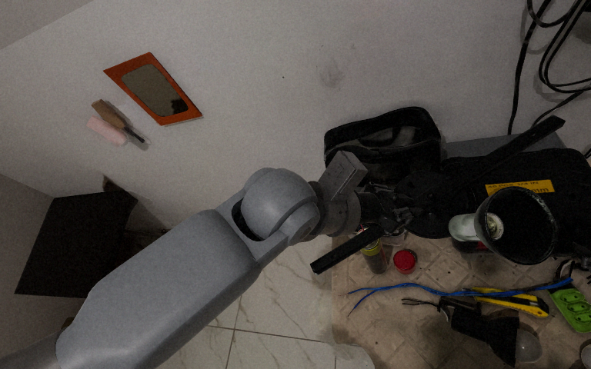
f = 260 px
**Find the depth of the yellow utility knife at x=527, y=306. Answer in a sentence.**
The range from the camera to the yellow utility knife at x=527, y=306 is 57.7 cm.

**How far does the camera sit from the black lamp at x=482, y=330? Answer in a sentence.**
The distance between the camera and the black lamp at x=482, y=330 comes out to 55.1 cm.

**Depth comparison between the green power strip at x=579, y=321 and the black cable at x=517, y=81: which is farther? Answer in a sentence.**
Given the green power strip at x=579, y=321 and the black cable at x=517, y=81, the farther one from the lens is the black cable.

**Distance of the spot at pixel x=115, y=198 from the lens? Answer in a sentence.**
The camera sees the spot at pixel x=115, y=198 at a depth of 149.7 cm.

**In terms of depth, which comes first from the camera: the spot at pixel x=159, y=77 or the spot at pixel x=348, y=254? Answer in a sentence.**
In the depth comparison of the spot at pixel x=159, y=77 and the spot at pixel x=348, y=254, the closer one is the spot at pixel x=348, y=254.

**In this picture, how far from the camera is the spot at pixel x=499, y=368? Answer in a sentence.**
The estimated depth of the spot at pixel x=499, y=368 from the camera is 55.1 cm.

